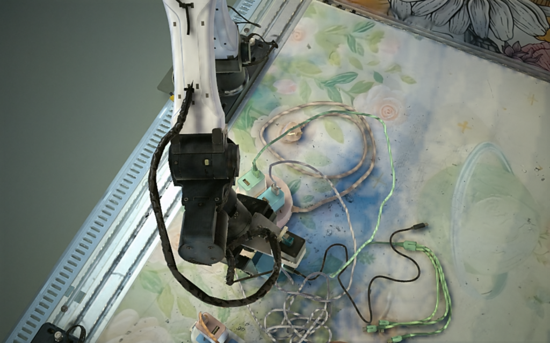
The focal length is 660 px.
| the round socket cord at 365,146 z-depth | 44.4 in |
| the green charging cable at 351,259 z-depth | 37.2 in |
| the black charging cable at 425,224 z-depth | 41.5 in |
